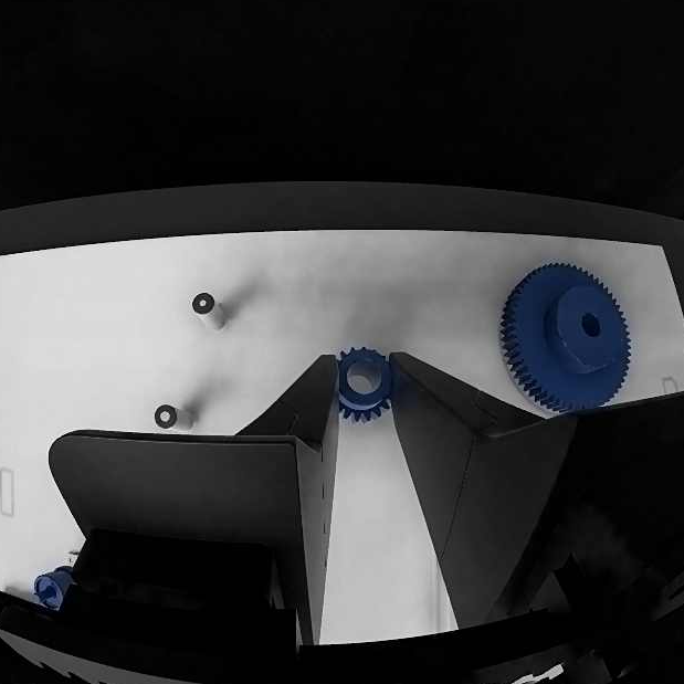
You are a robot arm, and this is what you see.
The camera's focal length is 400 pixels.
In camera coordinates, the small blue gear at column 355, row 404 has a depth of 10.6 cm.
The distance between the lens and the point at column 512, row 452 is 5.1 cm.
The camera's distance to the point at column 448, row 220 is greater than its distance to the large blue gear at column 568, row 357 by 4.1 cm.
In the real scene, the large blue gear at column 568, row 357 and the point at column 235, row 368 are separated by 12.1 cm, point to point.
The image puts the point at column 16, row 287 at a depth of 14.4 cm.
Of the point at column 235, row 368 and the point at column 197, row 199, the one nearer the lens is the point at column 235, row 368.
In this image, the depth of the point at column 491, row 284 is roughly 15.7 cm.
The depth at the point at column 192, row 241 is 15.5 cm.
